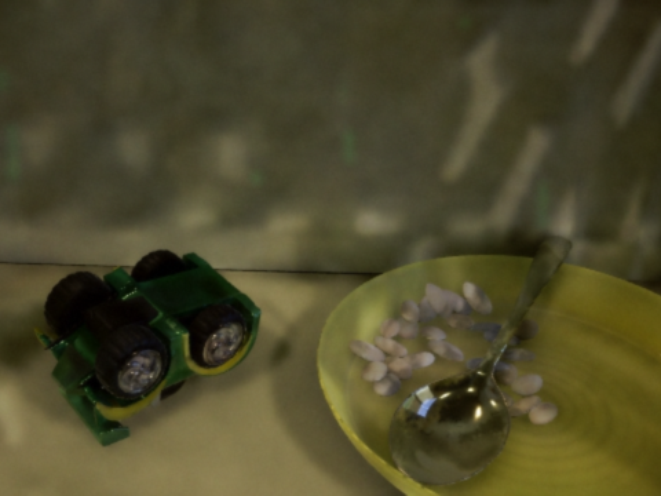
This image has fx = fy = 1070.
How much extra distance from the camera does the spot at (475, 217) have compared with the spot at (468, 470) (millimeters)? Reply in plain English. The spot at (475, 217) is farther from the camera than the spot at (468, 470) by 130 mm.
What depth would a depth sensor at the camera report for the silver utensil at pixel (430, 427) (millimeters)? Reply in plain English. From the lens, the silver utensil at pixel (430, 427) is about 425 mm away.
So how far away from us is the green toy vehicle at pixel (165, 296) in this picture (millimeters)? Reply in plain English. The green toy vehicle at pixel (165, 296) sits 425 mm from the camera.
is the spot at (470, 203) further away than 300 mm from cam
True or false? True
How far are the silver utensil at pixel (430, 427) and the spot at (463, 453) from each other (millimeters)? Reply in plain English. As the crow flies, the silver utensil at pixel (430, 427) to the spot at (463, 453) is 19 mm.
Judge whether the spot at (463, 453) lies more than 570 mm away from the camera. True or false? False
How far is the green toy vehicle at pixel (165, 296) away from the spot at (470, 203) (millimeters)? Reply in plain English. Measured in 3D, the distance from the green toy vehicle at pixel (165, 296) to the spot at (470, 203) is 169 mm.
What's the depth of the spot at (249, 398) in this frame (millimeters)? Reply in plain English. The spot at (249, 398) is at a depth of 441 mm.
